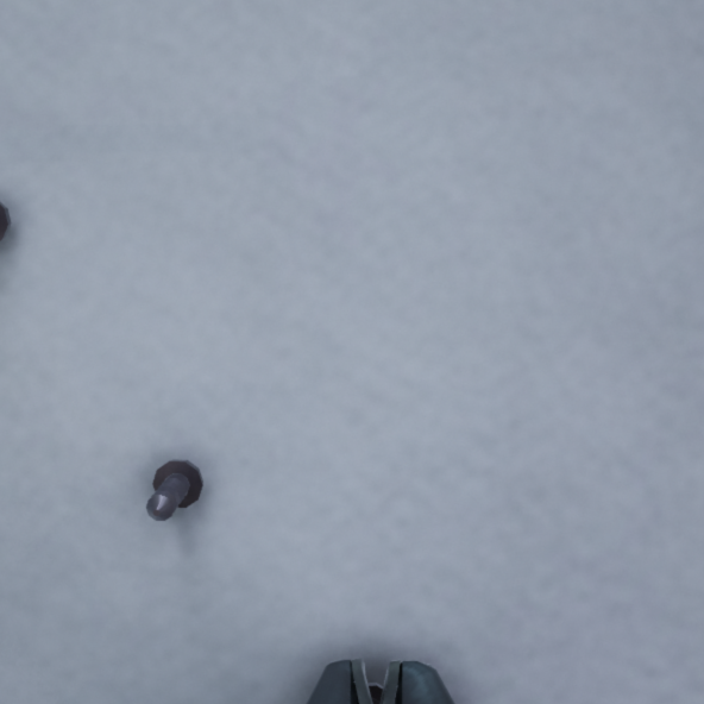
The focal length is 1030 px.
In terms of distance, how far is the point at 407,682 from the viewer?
0.291 ft

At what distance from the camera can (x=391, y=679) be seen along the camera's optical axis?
0.291 feet

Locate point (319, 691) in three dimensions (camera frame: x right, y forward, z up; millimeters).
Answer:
(-3, 87, -29)

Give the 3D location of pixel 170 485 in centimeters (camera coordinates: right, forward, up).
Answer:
(-1.6, 9.0, -1.2)

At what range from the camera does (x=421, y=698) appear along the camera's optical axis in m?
0.085

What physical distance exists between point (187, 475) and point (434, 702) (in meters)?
0.030

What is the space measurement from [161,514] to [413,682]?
2.6cm

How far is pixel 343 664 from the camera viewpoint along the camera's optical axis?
92 mm

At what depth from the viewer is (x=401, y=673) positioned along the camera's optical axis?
3.56 inches

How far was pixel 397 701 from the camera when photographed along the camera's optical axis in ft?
0.281

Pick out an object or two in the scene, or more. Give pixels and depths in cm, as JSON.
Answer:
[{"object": "small metal screw", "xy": [180, 484], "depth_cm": 9.2}]

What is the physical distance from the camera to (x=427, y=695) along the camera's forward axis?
0.086m

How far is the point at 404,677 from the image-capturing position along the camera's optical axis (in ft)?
0.294
